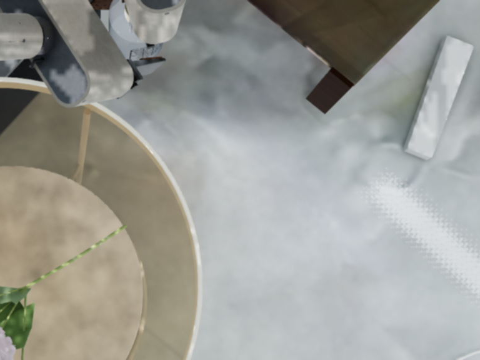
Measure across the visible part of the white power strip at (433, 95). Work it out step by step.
Actual size ~ 6.9 cm
Edges: (423, 92), (452, 103)
Apparent size = sqrt((452 - 423)**2 + (103 - 92)**2) = 31 px
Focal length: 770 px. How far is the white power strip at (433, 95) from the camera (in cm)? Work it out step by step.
Depth = focal length * actual size / apparent size = 770 * 6.9 / 31 = 171.4 cm
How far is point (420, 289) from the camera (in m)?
1.66
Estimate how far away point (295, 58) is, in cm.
171.2
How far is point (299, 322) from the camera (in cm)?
160.0
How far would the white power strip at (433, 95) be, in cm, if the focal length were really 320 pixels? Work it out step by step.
Depth = focal length * actual size / apparent size = 320 * 6.9 / 31 = 71.2 cm
